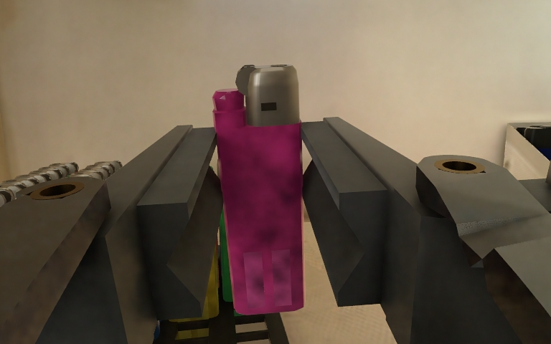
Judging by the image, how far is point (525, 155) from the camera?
325 mm

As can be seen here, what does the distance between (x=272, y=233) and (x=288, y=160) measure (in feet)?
0.076

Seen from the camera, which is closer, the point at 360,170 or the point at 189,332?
the point at 360,170

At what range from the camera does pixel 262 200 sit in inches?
4.22

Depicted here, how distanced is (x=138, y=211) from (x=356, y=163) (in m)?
0.039

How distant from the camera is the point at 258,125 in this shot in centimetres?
10.0

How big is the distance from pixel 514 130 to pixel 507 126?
0.035 ft

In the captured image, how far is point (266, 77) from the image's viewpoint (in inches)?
3.76

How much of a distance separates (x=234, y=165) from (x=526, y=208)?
7.5 centimetres

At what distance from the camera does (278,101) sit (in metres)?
0.098

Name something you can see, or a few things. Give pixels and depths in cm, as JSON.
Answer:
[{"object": "magenta lighter", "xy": [276, 191], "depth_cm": 10.6}]

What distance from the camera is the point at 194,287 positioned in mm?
63

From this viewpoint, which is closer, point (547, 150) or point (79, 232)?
point (79, 232)

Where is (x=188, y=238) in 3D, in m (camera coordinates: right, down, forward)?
(-0.017, 0.013, 0.072)

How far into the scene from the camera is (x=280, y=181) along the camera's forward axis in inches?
4.15

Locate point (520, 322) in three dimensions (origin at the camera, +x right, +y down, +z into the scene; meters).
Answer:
(0.017, 0.010, 0.026)

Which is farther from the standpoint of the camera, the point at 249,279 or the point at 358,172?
the point at 249,279

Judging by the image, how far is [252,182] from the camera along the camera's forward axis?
10.5 cm
